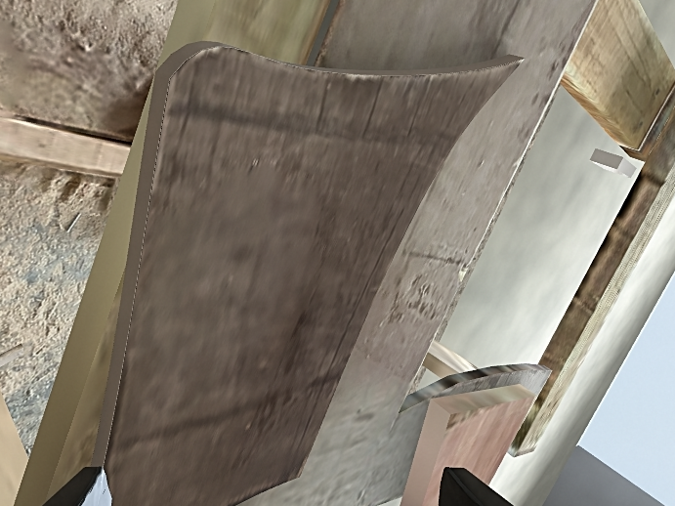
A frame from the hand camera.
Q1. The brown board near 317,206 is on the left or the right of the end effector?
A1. Right

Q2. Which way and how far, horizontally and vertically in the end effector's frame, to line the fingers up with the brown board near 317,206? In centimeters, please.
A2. 2.0 centimeters right, 3.6 centimeters up

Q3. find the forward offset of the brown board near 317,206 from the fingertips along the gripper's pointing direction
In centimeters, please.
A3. Roughly 10.5 centimeters

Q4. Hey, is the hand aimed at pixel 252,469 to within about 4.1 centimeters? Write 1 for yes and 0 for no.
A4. 0

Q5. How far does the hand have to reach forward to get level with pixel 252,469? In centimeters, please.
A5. Roughly 11.5 centimeters

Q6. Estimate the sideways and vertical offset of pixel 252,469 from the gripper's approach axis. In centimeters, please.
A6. 0.6 centimeters left, 10.0 centimeters down

